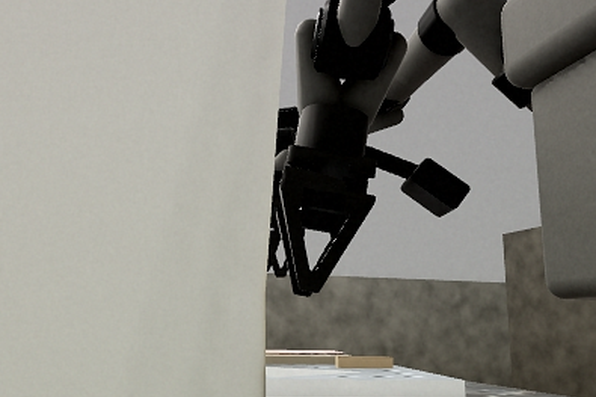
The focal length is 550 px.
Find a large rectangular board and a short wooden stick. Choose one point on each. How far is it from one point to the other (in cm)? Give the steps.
Large rectangular board: at (388, 382), depth ≈ 35.3 cm
Short wooden stick: at (338, 360), depth ≈ 44.6 cm
Offset in the image plane ≈ 1.7 cm
Depth offset = 44.6 − 35.3 = 9.3 cm
Distance = √(offset in the image plane² + depth offset²) = √(1.7² + 9.3²) = 9.5 cm
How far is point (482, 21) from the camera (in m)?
0.800
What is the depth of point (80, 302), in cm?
8.5
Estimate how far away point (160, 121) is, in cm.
10.2
